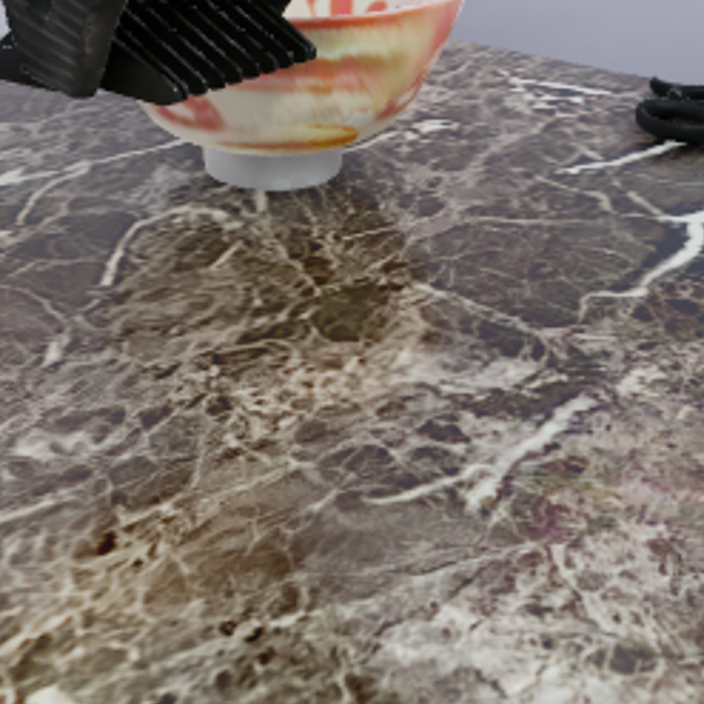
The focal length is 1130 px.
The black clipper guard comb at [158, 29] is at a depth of 0.21 meters.
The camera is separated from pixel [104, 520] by 0.20 meters.
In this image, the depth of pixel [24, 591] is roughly 0.19 meters.
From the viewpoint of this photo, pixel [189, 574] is 0.19 meters away.
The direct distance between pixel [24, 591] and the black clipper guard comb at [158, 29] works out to 0.11 meters.
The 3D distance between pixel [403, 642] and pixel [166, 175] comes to 0.21 meters.
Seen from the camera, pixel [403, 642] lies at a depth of 0.18 meters.
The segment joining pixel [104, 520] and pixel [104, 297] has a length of 0.09 meters.
